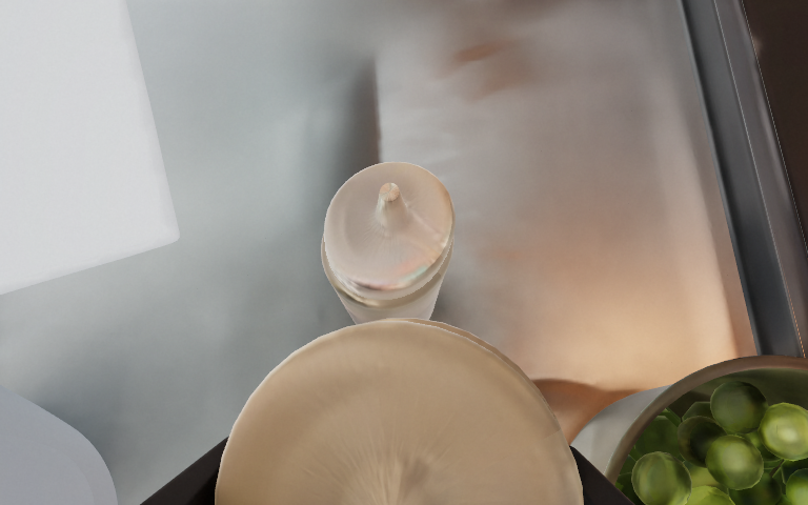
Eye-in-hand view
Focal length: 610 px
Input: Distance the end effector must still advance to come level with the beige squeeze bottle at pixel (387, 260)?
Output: 9.9 centimeters or so.
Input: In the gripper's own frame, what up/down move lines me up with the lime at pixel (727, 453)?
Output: It's 10.9 centimeters down in the gripper's frame.
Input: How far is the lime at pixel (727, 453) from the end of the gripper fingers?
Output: Looks like 21.2 centimeters.
